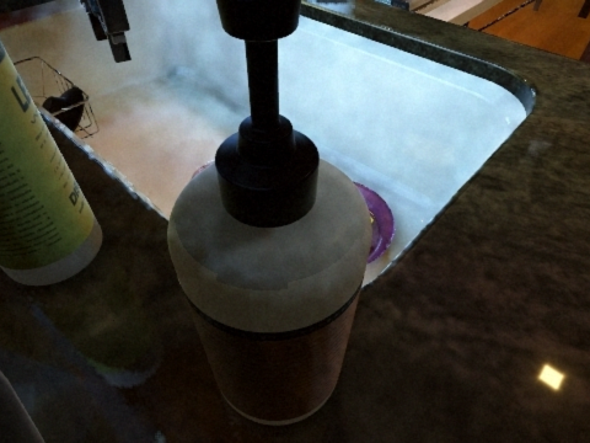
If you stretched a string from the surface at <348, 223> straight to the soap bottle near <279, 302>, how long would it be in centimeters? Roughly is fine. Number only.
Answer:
3
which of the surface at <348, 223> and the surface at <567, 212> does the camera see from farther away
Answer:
surface at <567, 212>
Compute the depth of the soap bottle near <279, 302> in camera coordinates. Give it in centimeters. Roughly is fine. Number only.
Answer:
10
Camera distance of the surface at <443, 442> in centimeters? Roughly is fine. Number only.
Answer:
19
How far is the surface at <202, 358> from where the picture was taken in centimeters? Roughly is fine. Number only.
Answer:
21
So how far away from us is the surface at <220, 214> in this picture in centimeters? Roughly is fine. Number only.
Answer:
11
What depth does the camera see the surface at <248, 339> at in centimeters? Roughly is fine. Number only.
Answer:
12
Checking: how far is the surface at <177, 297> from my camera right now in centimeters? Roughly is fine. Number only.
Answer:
24
